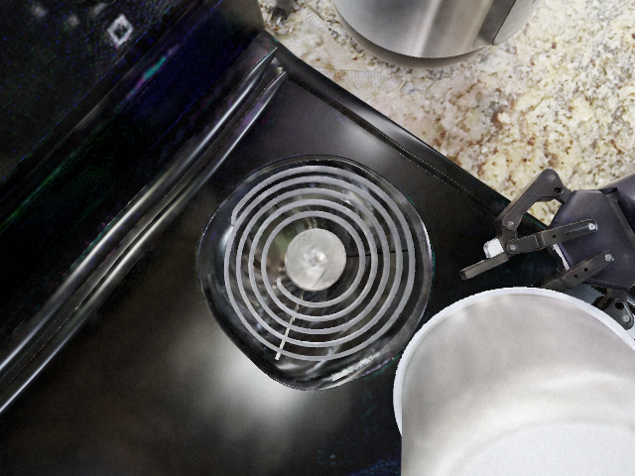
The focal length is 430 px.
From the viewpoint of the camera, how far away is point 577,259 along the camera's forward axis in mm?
334

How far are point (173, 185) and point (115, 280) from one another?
0.105 metres

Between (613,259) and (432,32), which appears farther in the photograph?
(432,32)

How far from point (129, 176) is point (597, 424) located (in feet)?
1.348

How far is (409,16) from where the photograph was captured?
16.64 inches

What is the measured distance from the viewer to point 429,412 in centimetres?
25.3

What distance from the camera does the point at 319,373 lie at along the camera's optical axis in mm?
409

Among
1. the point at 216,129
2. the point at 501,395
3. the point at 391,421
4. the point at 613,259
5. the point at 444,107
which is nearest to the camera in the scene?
the point at 501,395

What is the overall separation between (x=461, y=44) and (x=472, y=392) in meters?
0.373

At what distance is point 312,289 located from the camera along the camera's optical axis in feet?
1.317

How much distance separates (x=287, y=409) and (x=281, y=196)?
0.196 m

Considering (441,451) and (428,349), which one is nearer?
(441,451)

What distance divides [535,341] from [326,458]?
21.5cm

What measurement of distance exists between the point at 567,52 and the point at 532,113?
0.316ft

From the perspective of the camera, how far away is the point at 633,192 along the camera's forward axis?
1.033 feet

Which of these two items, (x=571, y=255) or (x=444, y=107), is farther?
(x=444, y=107)

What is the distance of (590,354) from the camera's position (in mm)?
234

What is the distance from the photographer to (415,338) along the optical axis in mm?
353

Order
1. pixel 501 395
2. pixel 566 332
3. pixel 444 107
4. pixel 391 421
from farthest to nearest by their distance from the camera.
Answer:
pixel 444 107, pixel 391 421, pixel 566 332, pixel 501 395

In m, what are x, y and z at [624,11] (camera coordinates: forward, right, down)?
(0.536, 0.382, -0.282)

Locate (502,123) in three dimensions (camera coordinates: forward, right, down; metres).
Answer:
(0.505, 0.217, -0.134)

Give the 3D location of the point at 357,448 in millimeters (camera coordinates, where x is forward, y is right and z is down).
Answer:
(377, 35, 185)

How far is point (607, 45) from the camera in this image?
0.525 metres
